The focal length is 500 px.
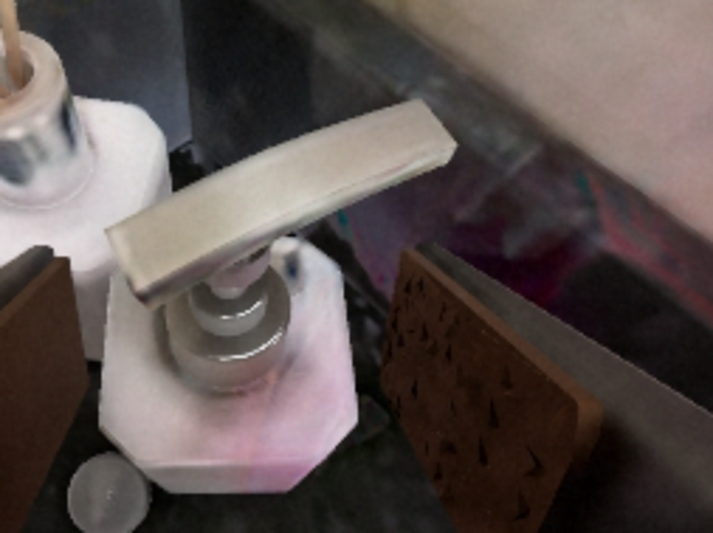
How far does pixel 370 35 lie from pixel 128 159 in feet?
0.23

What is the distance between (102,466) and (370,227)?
0.12 meters

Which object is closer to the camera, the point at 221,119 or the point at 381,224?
the point at 381,224

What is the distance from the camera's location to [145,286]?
2.58 inches

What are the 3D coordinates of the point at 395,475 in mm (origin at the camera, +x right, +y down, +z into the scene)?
(13, 73, 173)

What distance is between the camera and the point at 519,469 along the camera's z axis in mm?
51

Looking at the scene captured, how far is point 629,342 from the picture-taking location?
0.459ft

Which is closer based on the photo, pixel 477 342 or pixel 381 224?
pixel 477 342

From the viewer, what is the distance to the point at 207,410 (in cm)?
10.0

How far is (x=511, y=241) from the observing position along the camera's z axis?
147 mm

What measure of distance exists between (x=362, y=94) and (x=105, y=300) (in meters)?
0.09

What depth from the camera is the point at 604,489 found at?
4.4cm

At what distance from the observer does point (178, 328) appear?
0.09 m

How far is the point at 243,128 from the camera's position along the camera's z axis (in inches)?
7.88

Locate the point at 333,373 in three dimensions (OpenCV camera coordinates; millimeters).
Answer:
(-6, 24, 113)

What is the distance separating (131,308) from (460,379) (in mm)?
79
